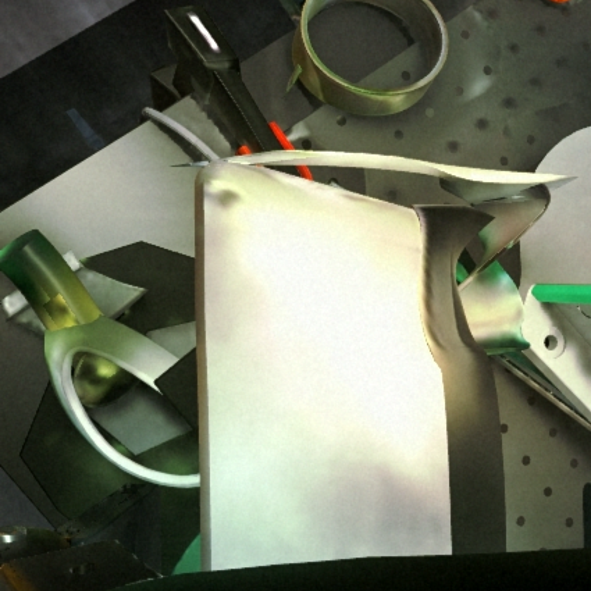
[request] How far does the hand need to go straight ahead to be even with the spot at pixel x=570, y=537?
[reply] 266 mm
[request] How far does the hand need to go straight ahead to be even with the spot at pixel x=590, y=387?
[reply] 212 mm
[request] Which side would I find the spot at pixel x=590, y=387 on relative to my fingers, left or right?
[reply] Right
[request] Calculate the gripper-frame translation, excluding approach, that aligns the gripper with the spot at pixel x=570, y=537.
[reply] Right 129 mm and down 93 mm
